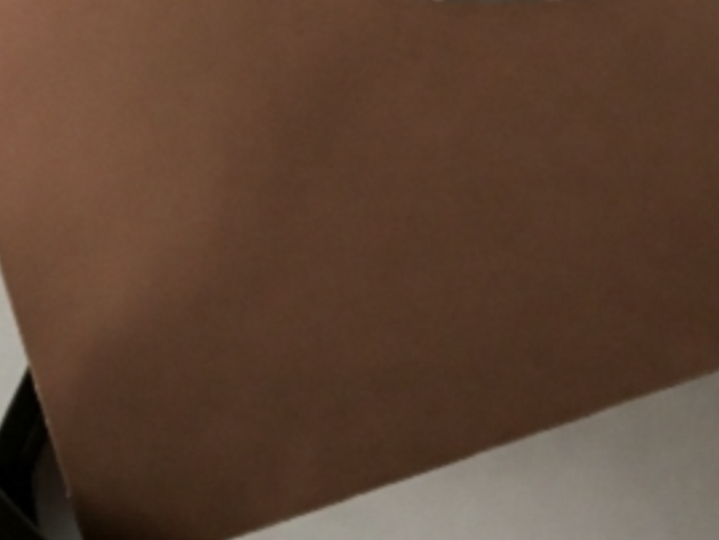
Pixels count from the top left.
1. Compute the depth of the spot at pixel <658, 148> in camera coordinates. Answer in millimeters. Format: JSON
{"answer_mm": 142}
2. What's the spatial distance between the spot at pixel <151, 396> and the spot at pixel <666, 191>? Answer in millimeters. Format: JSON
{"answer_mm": 56}
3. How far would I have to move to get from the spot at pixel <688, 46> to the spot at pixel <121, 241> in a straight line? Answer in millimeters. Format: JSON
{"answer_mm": 61}
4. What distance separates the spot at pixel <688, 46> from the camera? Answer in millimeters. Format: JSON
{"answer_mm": 142}
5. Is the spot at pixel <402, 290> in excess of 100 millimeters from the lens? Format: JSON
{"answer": true}
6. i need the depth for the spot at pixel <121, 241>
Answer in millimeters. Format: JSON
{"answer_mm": 145}
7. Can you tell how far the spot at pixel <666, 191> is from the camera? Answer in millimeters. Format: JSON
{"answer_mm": 142}
